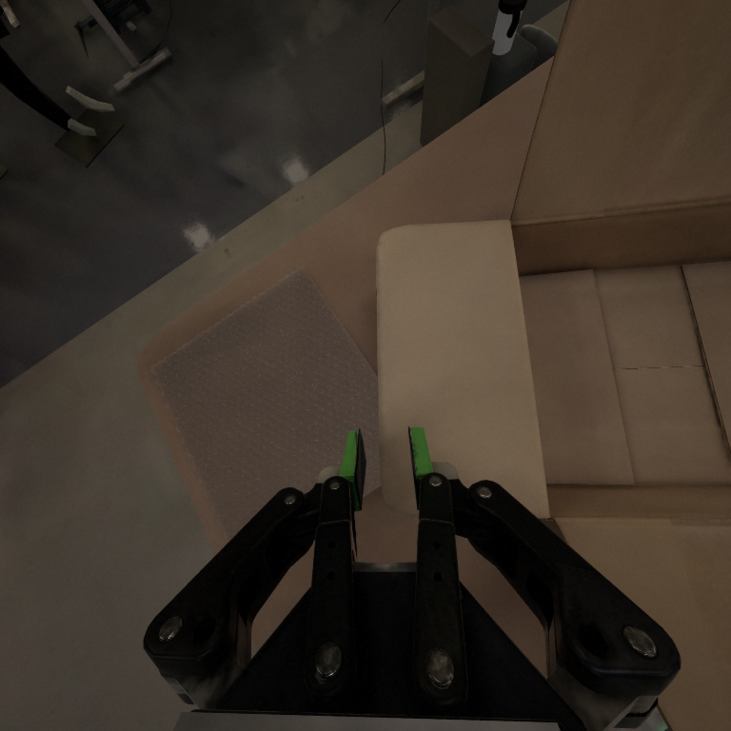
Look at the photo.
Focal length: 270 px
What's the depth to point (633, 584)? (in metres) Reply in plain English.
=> 0.16 m from the camera.
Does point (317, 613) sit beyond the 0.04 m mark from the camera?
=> Yes
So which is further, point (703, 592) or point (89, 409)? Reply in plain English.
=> I think point (89, 409).
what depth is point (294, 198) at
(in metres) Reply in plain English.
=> It's about 1.49 m away.
